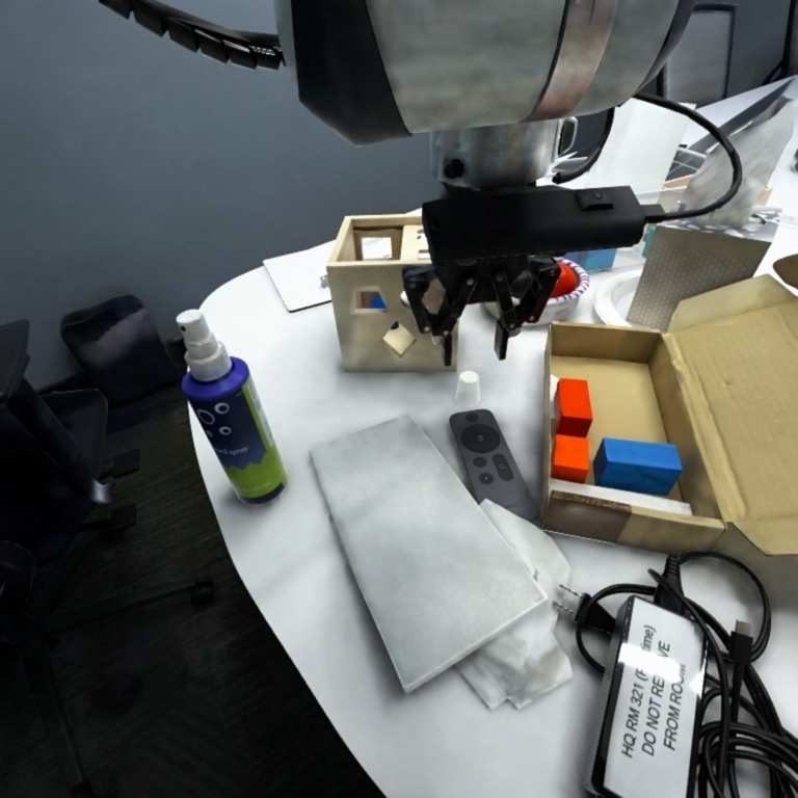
Between the white bottle cap @ (x=466, y=397) and the chair @ (x=37, y=499), the one that comes first in depth is the white bottle cap.
By my estimate, the white slab @ (x=415, y=553) is 34.5cm from the camera.
Of the black power adapter @ (x=646, y=743) and the plain blue block @ (x=632, y=470), the camera is closer to the black power adapter.
